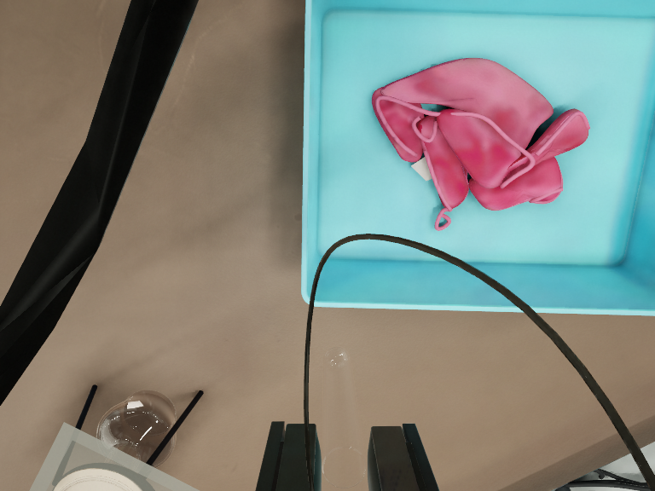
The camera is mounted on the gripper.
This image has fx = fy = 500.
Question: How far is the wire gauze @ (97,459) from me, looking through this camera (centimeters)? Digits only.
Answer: 41

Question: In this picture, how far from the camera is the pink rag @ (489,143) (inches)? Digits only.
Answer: 17

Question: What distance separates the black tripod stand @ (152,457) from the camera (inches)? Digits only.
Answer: 17

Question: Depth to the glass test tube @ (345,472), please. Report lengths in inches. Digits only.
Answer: 7

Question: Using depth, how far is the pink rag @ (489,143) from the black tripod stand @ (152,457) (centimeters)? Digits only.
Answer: 40

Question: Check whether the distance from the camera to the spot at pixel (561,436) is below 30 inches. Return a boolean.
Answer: True

